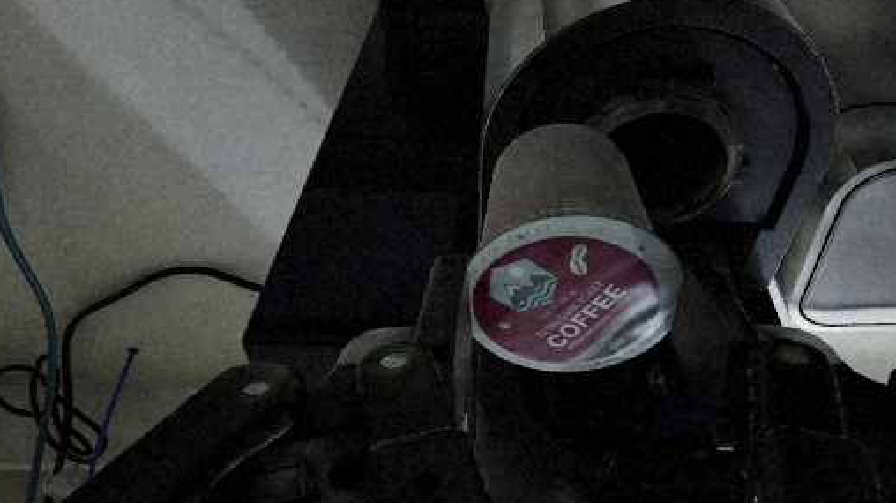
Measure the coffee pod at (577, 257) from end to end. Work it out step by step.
Actual size ≈ 5.9 cm
Opposite edges: (551, 370), (606, 137)
Size in pixels = √((606 − 551)² + (370 − 137)²) = 239 px
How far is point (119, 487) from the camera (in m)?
0.069
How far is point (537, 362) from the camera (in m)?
0.148
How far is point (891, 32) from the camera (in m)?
0.396
